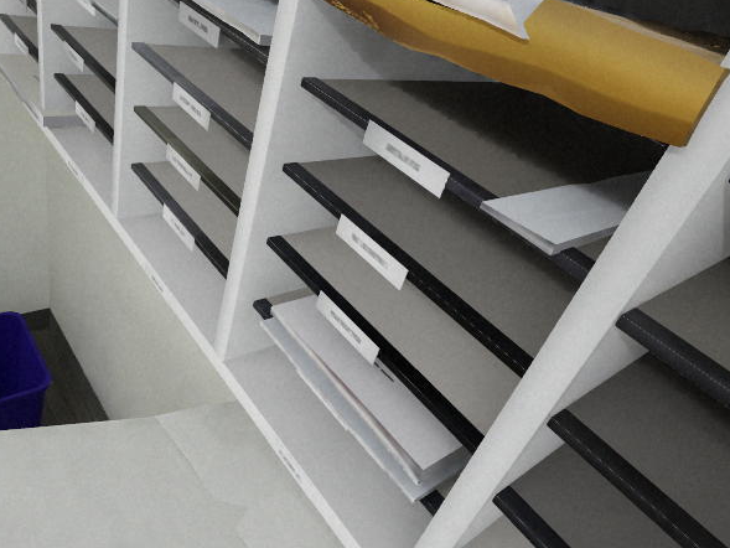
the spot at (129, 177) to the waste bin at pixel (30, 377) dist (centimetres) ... 149.4
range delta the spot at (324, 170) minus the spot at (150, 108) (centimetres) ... -15.2
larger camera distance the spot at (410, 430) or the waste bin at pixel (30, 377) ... waste bin at pixel (30, 377)
